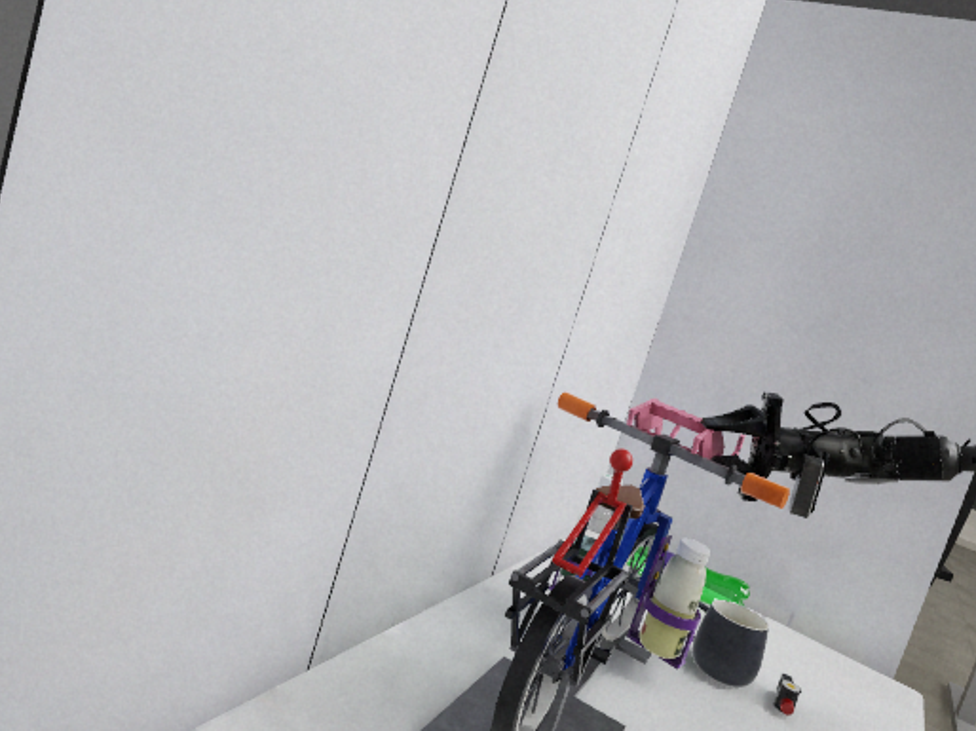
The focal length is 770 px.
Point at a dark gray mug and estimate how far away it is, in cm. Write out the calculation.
Position in the image: (726, 637)
Endpoints: (722, 683), (735, 604)
Apparent size = sqrt((735 - 722)^2 + (683 - 604)^2) = 80 px
True size: about 11.6 cm
Depth = focal length * true size / apparent size = 770 * 11.6 / 80 = 111.7 cm
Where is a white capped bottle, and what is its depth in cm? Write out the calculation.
Position in the image: (676, 597)
Endpoints: (671, 613), (695, 541)
Apparent size = sqrt((695 - 671)^2 + (613 - 541)^2) = 76 px
True size: about 9.4 cm
Depth = focal length * true size / apparent size = 770 * 9.4 / 76 = 95.2 cm
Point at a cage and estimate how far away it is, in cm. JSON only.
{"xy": [675, 663], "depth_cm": 97.4}
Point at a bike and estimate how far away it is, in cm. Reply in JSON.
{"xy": [515, 701], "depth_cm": 69.1}
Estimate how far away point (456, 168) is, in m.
0.751
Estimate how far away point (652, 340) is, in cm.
148.0
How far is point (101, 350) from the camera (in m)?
0.489
